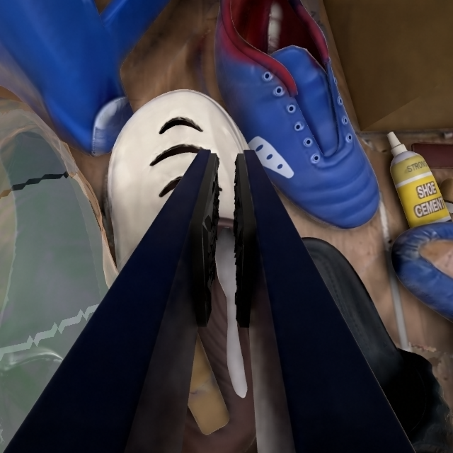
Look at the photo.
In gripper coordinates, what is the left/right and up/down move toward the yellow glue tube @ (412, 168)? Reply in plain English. The alignment correction needed for the yellow glue tube @ (412, 168) in the gripper's own frame is 16.6 cm to the right and 3.6 cm down.
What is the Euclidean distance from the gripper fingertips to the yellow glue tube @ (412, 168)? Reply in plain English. Measured at the fingertips, my distance to the yellow glue tube @ (412, 168) is 22.3 cm.
